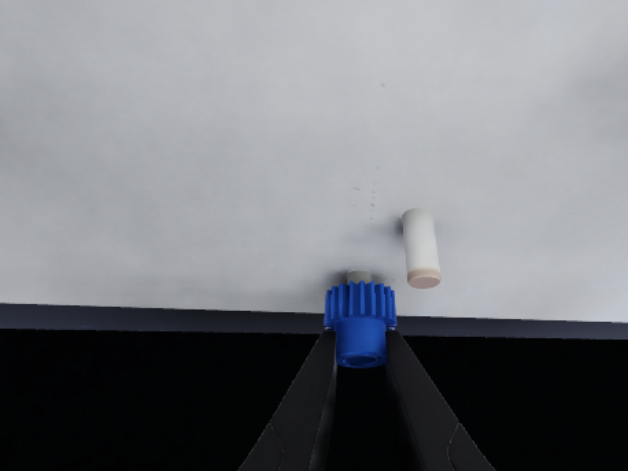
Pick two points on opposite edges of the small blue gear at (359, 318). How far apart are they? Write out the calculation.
Physical size ≈ 2.6 cm
Opposite edges: (359, 282), (359, 367)
Size in the image = 367 − 282 = 85 px
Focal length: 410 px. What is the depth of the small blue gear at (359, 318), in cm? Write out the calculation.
Distance from the camera = focal length × physical size / size in the image = 410 × 2.6 / 85 = 12.5 cm
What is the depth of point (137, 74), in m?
0.07
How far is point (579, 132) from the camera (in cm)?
7.9
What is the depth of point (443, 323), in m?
0.20
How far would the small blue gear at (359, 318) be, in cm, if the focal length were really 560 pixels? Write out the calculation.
Distance from the camera = focal length × physical size / size in the image = 560 × 2.6 / 85 = 17.1 cm
